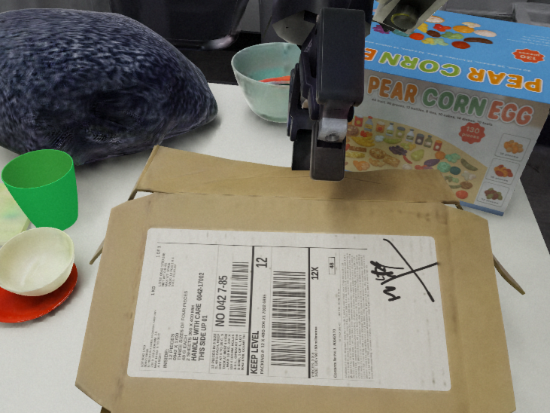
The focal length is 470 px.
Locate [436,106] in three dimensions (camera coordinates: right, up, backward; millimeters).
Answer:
(193, 119, -573)

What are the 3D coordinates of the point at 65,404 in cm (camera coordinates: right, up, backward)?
(-18.2, -17.2, -40.6)

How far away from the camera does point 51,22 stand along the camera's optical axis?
2.106 feet

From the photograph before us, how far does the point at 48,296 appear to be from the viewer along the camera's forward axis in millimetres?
490

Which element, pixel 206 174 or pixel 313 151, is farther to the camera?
pixel 206 174

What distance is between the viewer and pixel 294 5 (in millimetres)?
328

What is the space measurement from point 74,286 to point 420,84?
17.79 inches

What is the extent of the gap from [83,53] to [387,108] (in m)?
0.388

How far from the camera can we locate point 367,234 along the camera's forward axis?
33.5cm

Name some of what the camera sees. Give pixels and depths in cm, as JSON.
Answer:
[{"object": "small cream bowl", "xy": [52, 261], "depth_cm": 51.7}, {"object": "dark blue speckled cushion", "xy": [69, 80], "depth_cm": 55.7}, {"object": "brown cardboard box", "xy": [384, 358], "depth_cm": 30.1}, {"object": "green plastic cup", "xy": [50, 176], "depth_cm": 58.0}]

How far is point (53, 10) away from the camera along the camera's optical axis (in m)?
0.704

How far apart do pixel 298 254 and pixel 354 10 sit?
16.0cm

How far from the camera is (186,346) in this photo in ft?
0.996

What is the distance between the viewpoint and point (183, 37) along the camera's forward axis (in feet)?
5.014

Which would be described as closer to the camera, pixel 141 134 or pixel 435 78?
pixel 435 78

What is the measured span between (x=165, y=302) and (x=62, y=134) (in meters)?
0.345

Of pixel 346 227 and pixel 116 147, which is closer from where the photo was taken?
pixel 346 227

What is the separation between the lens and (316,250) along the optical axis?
330 mm
